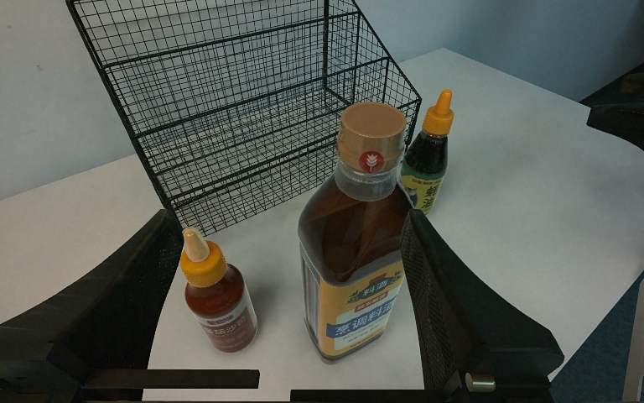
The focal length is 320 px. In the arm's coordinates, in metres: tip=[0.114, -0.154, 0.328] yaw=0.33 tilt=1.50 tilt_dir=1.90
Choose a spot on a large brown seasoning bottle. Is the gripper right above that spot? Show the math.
Large brown seasoning bottle: at (367, 251)
Where the gripper would land: (304, 376)
Gap right in the picture ≈ 0.041 m
Gap up in the picture ≈ 0.015 m
Picture right, in the arm's axes = (cos(yaw), sin(yaw)) = (cos(0.33), sin(0.33)) = (0.946, 0.324)
Picture up, in the arm's axes = (-sin(yaw), cos(yaw)) = (-0.324, 0.946)
Move = gap right × picture right + gap up × picture up = 0.041 × (0.946, 0.324) + 0.015 × (-0.324, 0.946) = (0.034, 0.027) m
Goal = tip + move = (0.114, -0.154) + (0.034, 0.027) = (0.148, -0.127) m
Length of the move = √(0.034² + 0.027²) = 0.043 m
Lined up (within 0.02 m)? 0.043 ≥ 0.02, so no
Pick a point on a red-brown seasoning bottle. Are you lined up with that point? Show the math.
Red-brown seasoning bottle: at (229, 313)
Where the gripper would land: (304, 376)
Gap right in the picture ≈ -0.062 m
Gap up in the picture ≈ 0.025 m
Picture right, in the arm's axes = (cos(yaw), sin(yaw)) = (cos(0.33), sin(0.33)) = (0.946, 0.324)
Picture up, in the arm's axes = (-sin(yaw), cos(yaw)) = (-0.324, 0.946)
Move = gap right × picture right + gap up × picture up = -0.062 × (0.946, 0.324) + 0.025 × (-0.324, 0.946) = (-0.067, 0.004) m
Goal = tip + move = (0.114, -0.154) + (-0.067, 0.004) = (0.047, -0.150) m
Length of the move = √((-0.067)² + 0.004²) = 0.067 m
Lined up (within 0.02 m)? 0.067 ≥ 0.02, so no
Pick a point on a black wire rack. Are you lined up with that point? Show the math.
Black wire rack: at (165, 196)
Where the gripper would land: (304, 376)
Gap right in the picture ≈ -0.171 m
Gap up in the picture ≈ 0.174 m
Picture right, in the arm's axes = (cos(yaw), sin(yaw)) = (cos(0.33), sin(0.33)) = (0.946, 0.324)
Picture up, in the arm's axes = (-sin(yaw), cos(yaw)) = (-0.324, 0.946)
Move = gap right × picture right + gap up × picture up = -0.171 × (0.946, 0.324) + 0.174 × (-0.324, 0.946) = (-0.218, 0.109) m
Goal = tip + move = (0.114, -0.154) + (-0.218, 0.109) = (-0.104, -0.045) m
Length of the move = √((-0.218)² + 0.109²) = 0.244 m
Lined up (within 0.02 m)? 0.244 ≥ 0.02, so no
